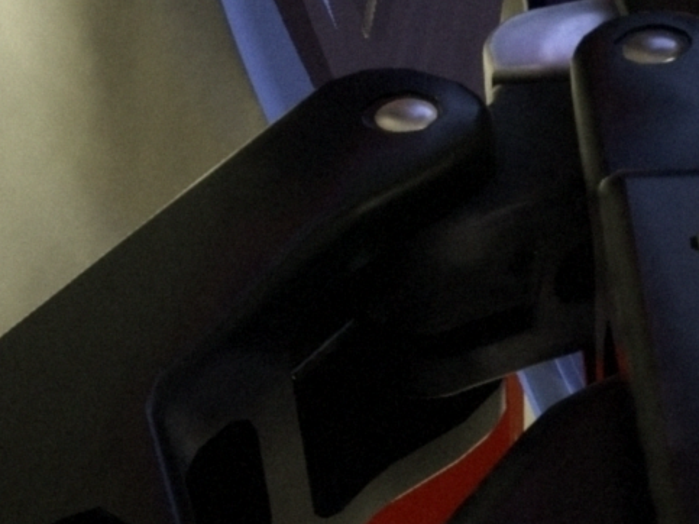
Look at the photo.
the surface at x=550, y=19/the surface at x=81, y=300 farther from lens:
The surface at x=550, y=19.
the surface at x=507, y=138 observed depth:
0.13 m.
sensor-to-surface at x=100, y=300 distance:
0.11 m.
